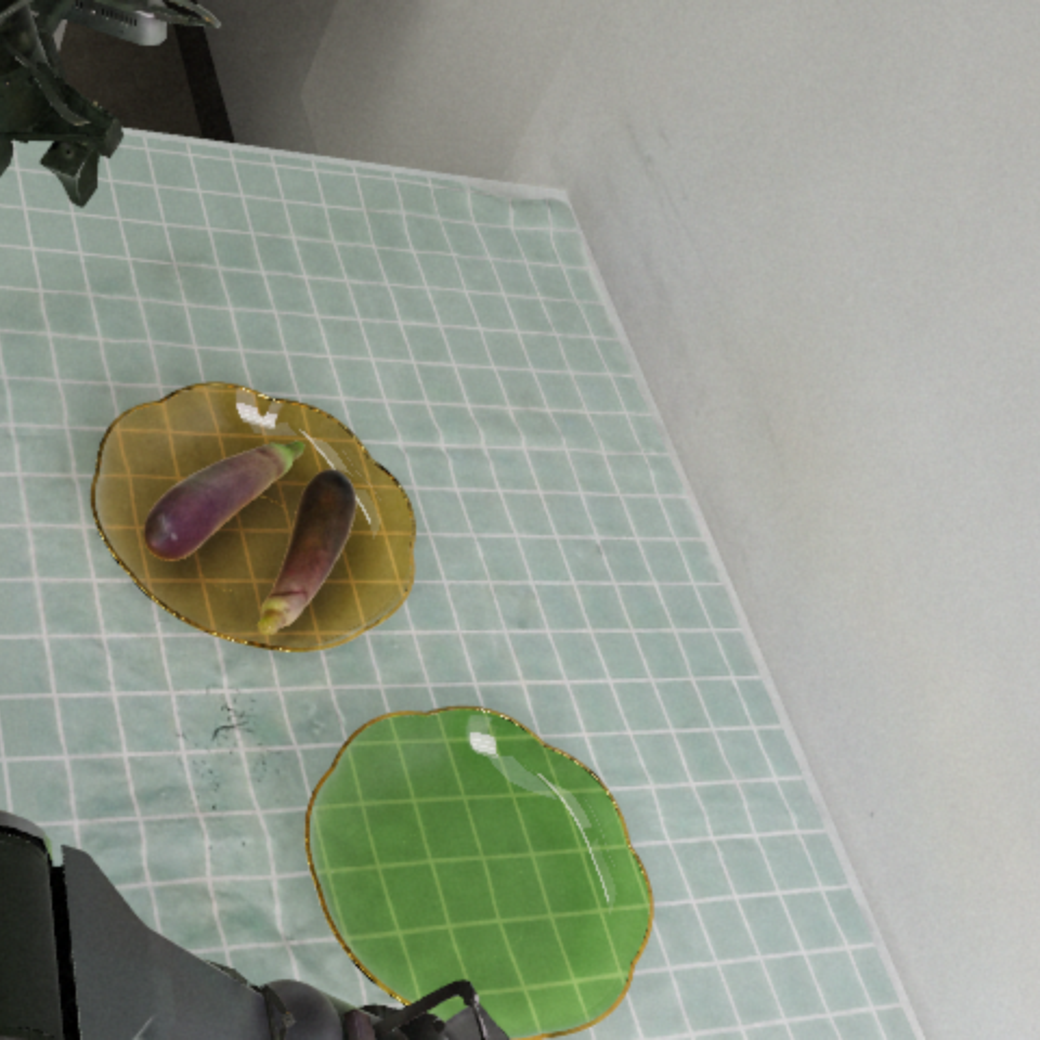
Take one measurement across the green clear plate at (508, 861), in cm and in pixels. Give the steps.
Real size: about 24.3 cm
Opposite edges: (324, 775), (632, 973)
Apparent size = sqrt((632 - 324)^2 + (973 - 775)^2) = 366 px
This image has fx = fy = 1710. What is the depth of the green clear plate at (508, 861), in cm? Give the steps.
Depth = focal length * real size / apparent size = 1710 * 24.3 / 366 = 113.5 cm
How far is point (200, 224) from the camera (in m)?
1.480
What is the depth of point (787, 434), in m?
1.421
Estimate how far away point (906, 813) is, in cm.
127.8
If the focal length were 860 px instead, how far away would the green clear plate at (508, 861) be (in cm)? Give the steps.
Depth = focal length * real size / apparent size = 860 * 24.3 / 366 = 57.1 cm
